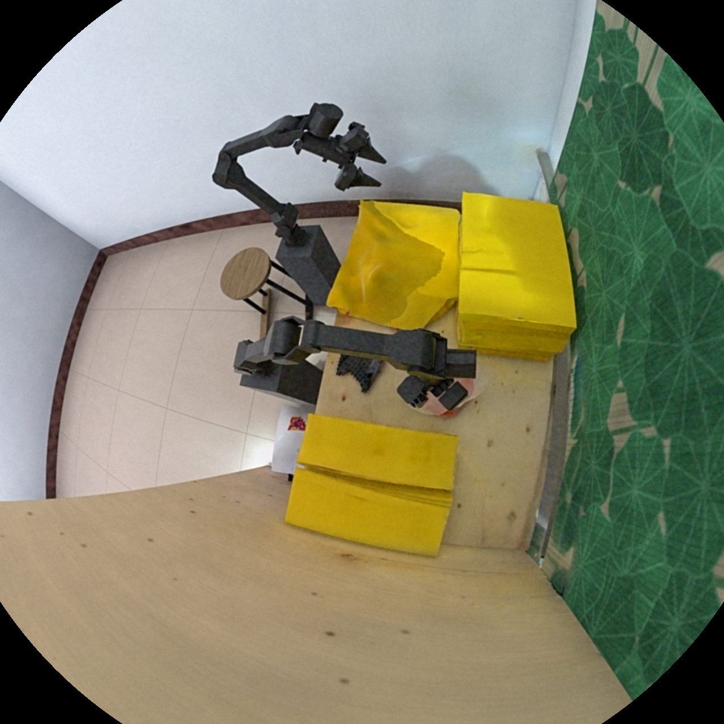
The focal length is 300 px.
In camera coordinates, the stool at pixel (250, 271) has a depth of 114.7 cm.
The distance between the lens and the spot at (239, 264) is 117.4 cm.
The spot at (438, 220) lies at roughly 77.8 cm from the camera.
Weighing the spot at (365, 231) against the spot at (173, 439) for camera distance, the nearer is the spot at (365, 231).
